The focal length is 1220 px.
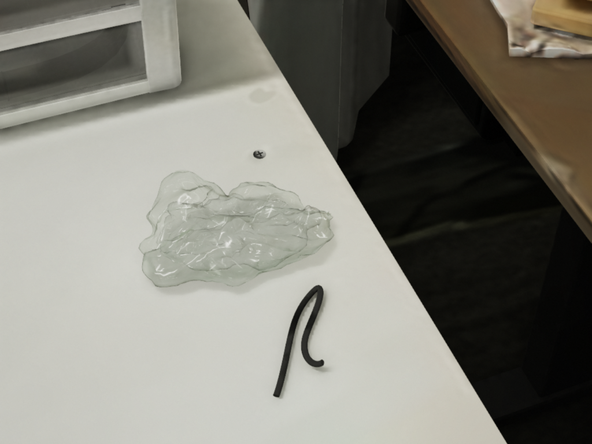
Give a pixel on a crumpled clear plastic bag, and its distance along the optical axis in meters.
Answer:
(221, 251), 0.606 meters

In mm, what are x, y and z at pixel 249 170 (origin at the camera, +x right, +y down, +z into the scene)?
(-26, -28, 668)

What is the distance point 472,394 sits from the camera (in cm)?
57.1

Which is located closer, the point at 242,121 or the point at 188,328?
the point at 188,328

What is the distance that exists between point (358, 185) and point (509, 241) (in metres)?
0.234

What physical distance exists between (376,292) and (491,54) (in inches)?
12.02

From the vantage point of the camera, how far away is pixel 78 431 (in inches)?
21.83

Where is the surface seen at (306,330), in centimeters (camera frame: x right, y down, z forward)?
(0.5, 5.3, 59.1)

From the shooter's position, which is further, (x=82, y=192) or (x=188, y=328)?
(x=82, y=192)

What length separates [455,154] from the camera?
71.89 inches

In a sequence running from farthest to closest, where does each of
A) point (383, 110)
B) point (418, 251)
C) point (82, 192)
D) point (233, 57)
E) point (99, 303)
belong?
point (383, 110) → point (418, 251) → point (233, 57) → point (82, 192) → point (99, 303)

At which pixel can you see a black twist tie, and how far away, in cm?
(278, 387), 56.8 cm

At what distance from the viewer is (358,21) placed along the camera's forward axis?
1.646 meters

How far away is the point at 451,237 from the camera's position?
1714 mm

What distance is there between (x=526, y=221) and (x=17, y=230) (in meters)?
1.198

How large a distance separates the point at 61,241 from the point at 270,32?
3.131ft

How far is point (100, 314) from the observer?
23.61 inches

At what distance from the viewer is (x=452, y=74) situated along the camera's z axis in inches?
72.64

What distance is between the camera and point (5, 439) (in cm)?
55.1
